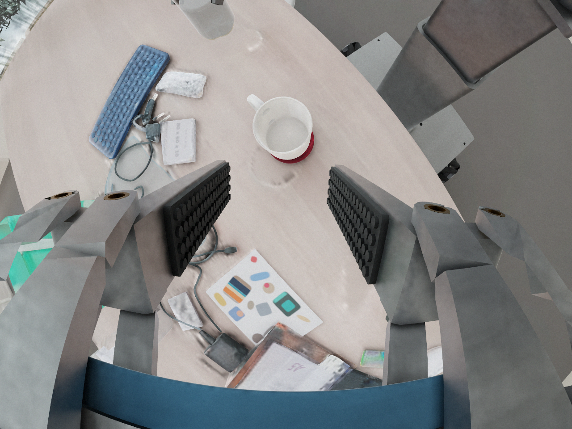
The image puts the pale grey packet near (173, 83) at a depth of 0.477m.
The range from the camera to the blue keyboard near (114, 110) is 0.493m.
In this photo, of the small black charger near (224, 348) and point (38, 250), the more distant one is the small black charger near (224, 348).
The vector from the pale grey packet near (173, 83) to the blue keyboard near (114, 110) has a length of 0.167m.
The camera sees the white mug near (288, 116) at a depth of 0.448m.
